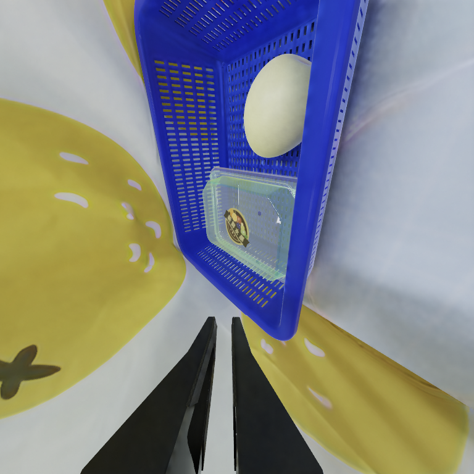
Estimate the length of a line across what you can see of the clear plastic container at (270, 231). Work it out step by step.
Real size ≈ 12.2 cm
Opposite edges: (240, 262), (251, 170)
Size in pixels = sqrt((251 - 240)^2 + (262 - 170)^2) = 93 px
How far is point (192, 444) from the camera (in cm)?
8.1
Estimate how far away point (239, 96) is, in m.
0.262
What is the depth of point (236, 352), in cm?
8.3
